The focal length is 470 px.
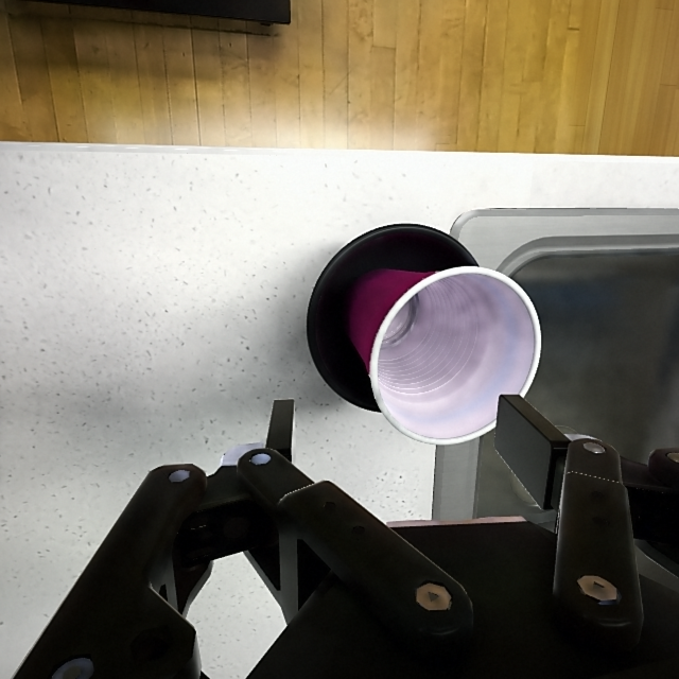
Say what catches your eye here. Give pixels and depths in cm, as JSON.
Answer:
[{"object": "pink cup", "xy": [453, 349], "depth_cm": 29.8}]

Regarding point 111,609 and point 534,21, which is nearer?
point 111,609

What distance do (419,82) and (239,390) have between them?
1.07 m

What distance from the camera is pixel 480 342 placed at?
0.28 meters

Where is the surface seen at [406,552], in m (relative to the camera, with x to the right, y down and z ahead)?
(0.011, 0.035, 0.078)

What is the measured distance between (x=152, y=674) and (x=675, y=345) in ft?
2.28

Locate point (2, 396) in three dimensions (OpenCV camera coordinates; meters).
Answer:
(-0.222, 0.037, 0.307)

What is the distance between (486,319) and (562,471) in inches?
6.06

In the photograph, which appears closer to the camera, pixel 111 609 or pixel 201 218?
pixel 111 609

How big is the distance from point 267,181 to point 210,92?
2.909 ft

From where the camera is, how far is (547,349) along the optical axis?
55.7 centimetres

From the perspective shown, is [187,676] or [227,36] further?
[227,36]

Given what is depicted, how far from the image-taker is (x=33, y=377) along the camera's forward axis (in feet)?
1.01

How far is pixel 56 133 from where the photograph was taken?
991 millimetres

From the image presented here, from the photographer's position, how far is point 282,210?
0.32m

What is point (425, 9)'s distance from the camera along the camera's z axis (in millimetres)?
1101

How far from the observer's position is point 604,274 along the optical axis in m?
0.54

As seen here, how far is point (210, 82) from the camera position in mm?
1035
